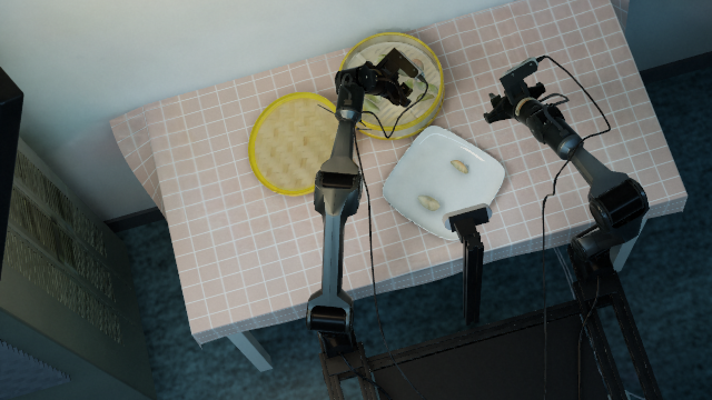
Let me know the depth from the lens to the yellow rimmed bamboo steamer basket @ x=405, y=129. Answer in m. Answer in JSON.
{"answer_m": 2.58}
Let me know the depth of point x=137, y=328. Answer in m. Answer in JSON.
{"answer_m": 3.15}
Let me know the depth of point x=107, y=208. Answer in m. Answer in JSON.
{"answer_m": 3.26}
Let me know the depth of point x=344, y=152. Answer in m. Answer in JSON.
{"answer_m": 2.30}
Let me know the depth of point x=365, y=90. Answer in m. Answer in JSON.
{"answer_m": 2.39}
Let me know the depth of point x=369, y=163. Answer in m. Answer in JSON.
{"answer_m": 2.61}
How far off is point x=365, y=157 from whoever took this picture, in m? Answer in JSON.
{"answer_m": 2.62}
